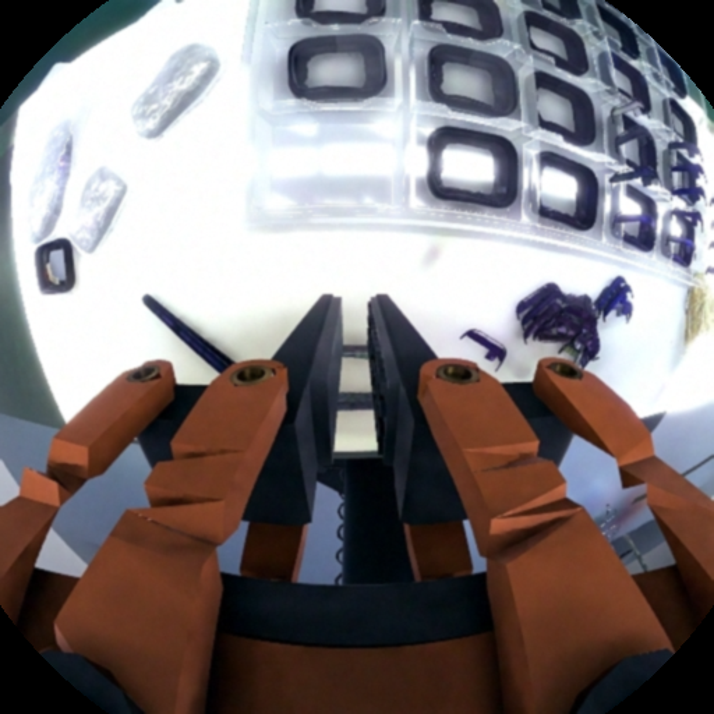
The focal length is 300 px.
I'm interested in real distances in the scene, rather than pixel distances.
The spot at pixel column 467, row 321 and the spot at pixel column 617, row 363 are 167 mm apart.
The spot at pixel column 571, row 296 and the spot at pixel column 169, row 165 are 284 mm apart.
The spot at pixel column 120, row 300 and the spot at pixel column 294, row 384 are 216 mm apart.
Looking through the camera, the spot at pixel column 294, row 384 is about 46 mm away.
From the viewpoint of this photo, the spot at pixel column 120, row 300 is 173 mm away.
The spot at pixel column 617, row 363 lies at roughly 199 mm from the camera.
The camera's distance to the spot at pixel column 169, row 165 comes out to 137 mm.
